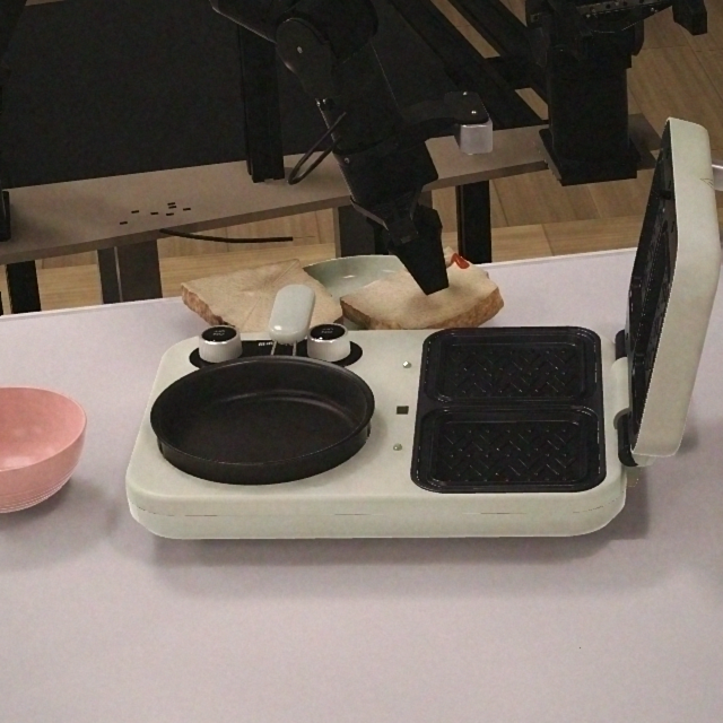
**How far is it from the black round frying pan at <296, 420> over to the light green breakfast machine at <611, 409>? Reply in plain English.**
That's roughly 0.23 m.

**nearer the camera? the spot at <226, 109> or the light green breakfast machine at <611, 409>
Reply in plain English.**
Looks like the light green breakfast machine at <611, 409>.

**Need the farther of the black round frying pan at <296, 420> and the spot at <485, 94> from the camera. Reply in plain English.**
The spot at <485, 94>.

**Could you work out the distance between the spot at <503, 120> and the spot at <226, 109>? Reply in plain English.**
It comes to 0.30 m.

